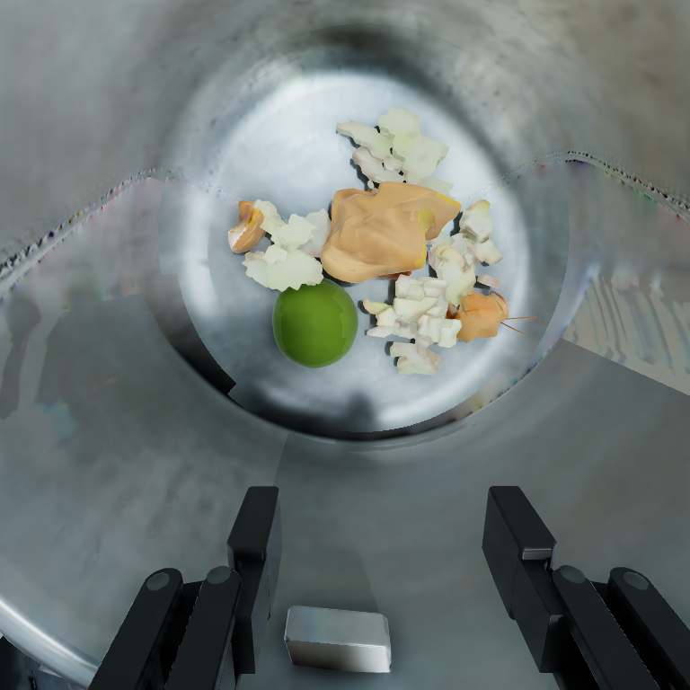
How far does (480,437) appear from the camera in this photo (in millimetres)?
240

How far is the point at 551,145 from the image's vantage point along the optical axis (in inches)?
8.63

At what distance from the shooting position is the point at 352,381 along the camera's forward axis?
0.864 ft

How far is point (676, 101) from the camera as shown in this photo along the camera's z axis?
0.143 metres

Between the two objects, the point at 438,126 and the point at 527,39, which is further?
the point at 438,126

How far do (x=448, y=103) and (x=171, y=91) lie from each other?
14.1 centimetres

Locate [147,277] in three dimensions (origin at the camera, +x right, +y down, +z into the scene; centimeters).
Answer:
(-10.8, -3.7, 22.7)

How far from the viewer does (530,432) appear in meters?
0.213

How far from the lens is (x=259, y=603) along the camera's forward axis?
0.074 m

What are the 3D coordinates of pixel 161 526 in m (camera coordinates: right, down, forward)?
(-0.066, 0.065, 0.149)

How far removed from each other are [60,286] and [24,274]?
0.72 inches

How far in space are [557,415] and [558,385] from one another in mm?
20

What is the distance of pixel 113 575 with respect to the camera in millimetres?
123

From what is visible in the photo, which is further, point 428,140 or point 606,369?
point 428,140

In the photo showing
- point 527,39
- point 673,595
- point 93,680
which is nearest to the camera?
point 93,680

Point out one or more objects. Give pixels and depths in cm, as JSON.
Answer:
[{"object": "lime", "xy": [311, 328], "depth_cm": 22.5}, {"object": "orange-brown food scrap", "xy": [243, 242], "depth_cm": 22.2}]

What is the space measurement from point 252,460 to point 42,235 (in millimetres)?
138

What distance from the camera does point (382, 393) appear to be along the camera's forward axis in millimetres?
265
